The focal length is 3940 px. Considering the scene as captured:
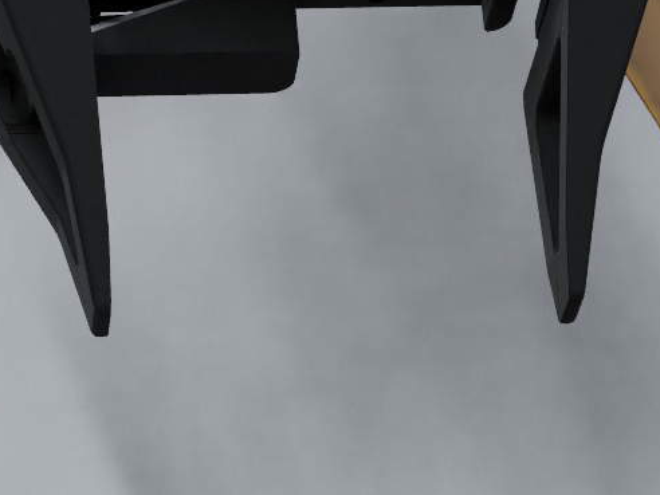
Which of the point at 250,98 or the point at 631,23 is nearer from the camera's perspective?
the point at 631,23

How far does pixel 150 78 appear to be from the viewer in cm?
90.1

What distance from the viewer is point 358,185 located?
1035 millimetres

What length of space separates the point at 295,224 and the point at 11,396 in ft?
0.324

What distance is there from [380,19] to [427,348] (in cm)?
13.8

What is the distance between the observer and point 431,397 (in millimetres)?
973

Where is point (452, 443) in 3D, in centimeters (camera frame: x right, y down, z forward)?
(3.0, 4.8, 96.1)

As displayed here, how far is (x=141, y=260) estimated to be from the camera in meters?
1.007

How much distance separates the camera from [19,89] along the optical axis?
2.899ft

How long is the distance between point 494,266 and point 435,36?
9.8 centimetres

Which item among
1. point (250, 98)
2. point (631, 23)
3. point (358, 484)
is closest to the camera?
point (631, 23)

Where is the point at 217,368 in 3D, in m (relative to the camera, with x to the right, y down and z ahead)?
(-0.028, 0.030, 0.977)

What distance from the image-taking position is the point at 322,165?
104.1 cm

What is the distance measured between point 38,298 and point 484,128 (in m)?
0.139

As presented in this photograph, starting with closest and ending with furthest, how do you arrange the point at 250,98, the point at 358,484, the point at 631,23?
the point at 631,23 → the point at 358,484 → the point at 250,98

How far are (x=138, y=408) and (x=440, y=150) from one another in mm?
131

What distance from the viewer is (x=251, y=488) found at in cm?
94.5

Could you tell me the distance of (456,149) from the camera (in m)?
1.049

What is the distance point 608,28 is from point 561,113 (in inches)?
0.84

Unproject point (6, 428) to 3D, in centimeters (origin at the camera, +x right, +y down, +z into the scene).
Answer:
(-7.9, 4.4, 95.6)

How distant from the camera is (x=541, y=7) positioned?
0.892 metres

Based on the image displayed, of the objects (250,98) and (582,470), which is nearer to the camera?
(582,470)
